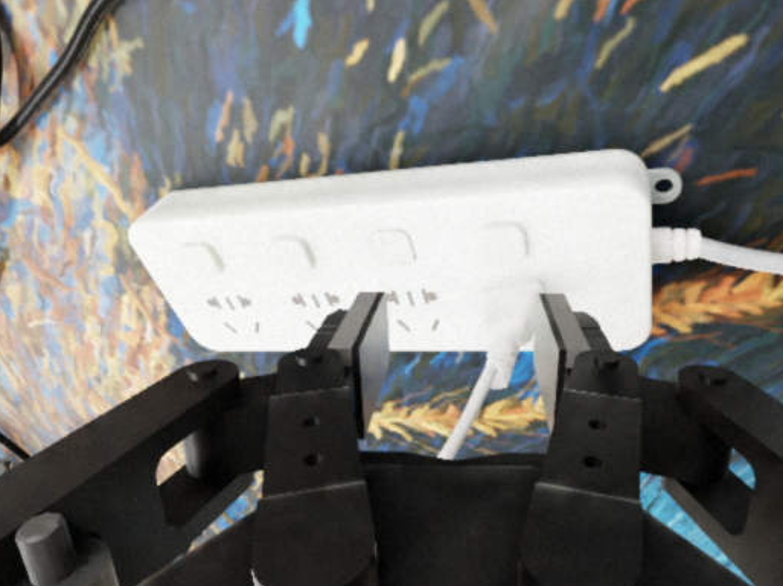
[request] How far must you still advance to be level with the light grey cable @ (489, 373)? Tell me briefly.
[reply] Around 2.0cm forward.
[request] I want to point straight at the light grey cable @ (489, 373). In my camera view, up or down? Tell me briefly.
[reply] Looks like down.
[request] The white power strip @ (223, 293), the white power cord plug @ (518, 305): which is nearer to the fingertips? Tell me briefly.
[reply] It's the white power cord plug that's closer.
[request] L/R offset to the light grey cable @ (489, 373) from the tips? Tell me briefly.
[reply] Should be 0.9cm to the right.
